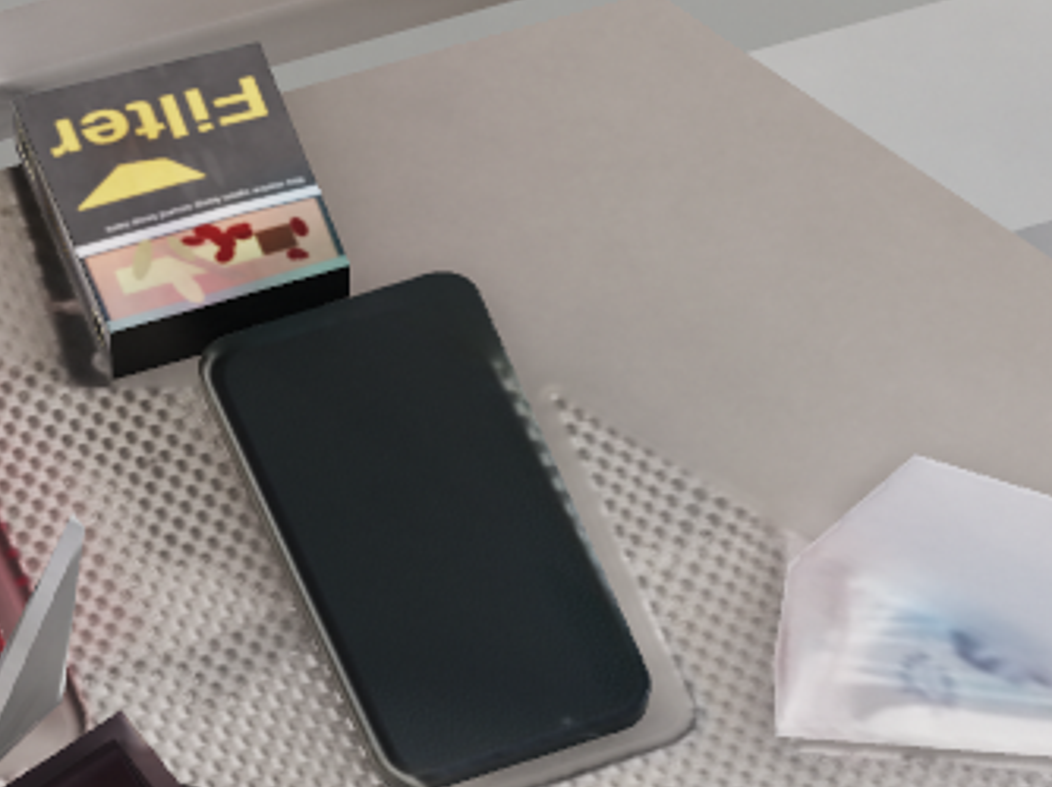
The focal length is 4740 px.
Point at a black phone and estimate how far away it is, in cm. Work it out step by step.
Pixel: (351, 467)
Endpoints: (292, 591), (560, 472)
Apparent size = sqrt((560 - 292)**2 + (591 - 472)**2) = 293 px
Actual size ~ 8.1 cm
Distance = focal length * actual size / apparent size = 4740 * 8.1 / 293 = 131.0 cm
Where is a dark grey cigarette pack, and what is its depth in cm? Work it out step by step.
Pixel: (174, 174)
Endpoints: (56, 247), (301, 149)
Apparent size = sqrt((301 - 56)**2 + (247 - 149)**2) = 264 px
Actual size ~ 7.3 cm
Distance = focal length * actual size / apparent size = 4740 * 7.3 / 264 = 131.1 cm
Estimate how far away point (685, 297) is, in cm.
133.5
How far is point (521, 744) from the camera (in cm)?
123.3
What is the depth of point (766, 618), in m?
1.275
